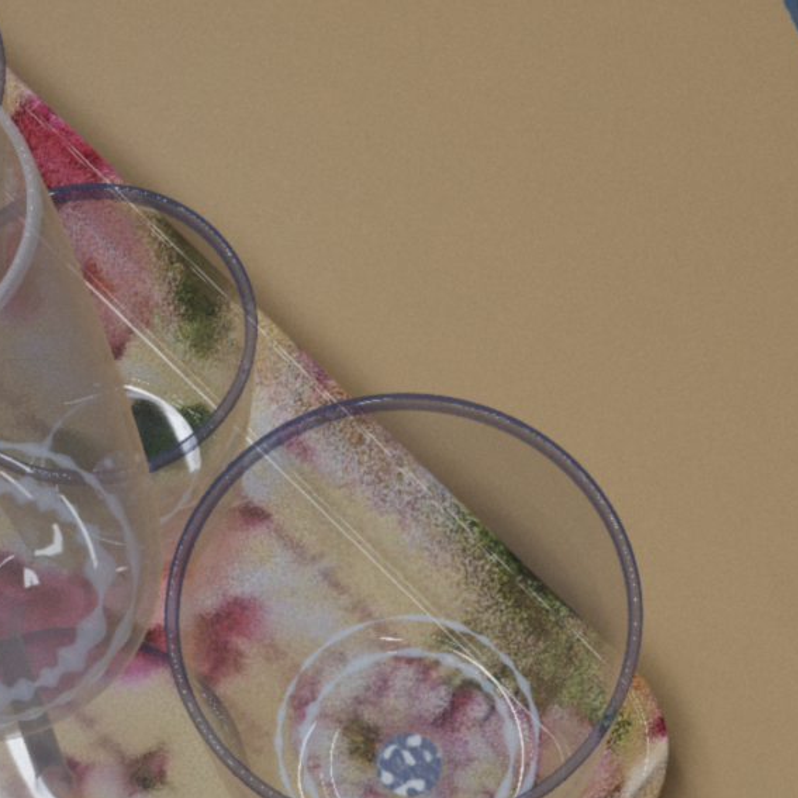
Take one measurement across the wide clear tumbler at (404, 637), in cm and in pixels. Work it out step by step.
Actual span ≈ 8.5 cm
Edge pixels: (180, 538), (611, 729)
Apparent span = √((611 − 180)² + (729 − 538)²) = 471 px
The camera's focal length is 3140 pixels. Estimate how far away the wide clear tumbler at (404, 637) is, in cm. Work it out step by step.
Distance = focal length × actual span / apparent span = 3140 × 8.5 / 471 = 56.7 cm
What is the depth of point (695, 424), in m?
0.672
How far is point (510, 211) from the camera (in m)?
0.693
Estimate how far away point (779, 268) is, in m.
0.688
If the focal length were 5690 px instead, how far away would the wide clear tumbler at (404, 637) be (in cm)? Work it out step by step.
Distance = focal length × actual span / apparent span = 5690 × 8.5 / 471 = 102.7 cm
